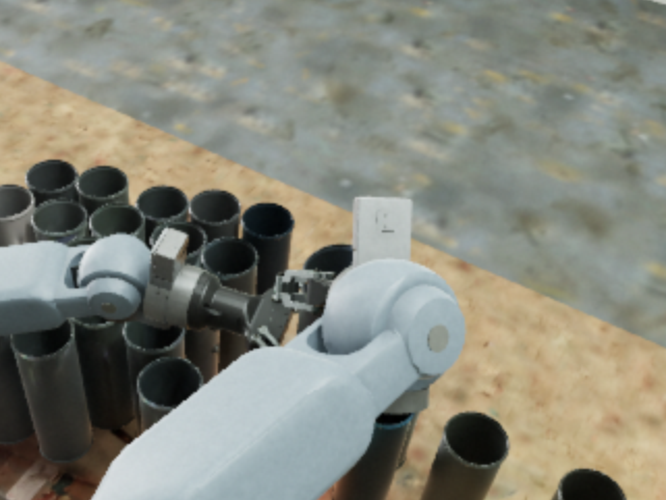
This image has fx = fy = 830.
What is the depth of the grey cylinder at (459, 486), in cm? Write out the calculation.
Real span ≈ 8.1 cm
Edge pixels: (428, 475), (485, 495)
Apparent span = √((485 − 428)² + (495 − 475)²) = 60 px
Depth = focal length × real span ÷ apparent span = 830 × 8.1 ÷ 60 = 112.0 cm
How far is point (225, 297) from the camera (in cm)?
96.1
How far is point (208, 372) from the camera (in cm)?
133.8
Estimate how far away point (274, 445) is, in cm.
48.3
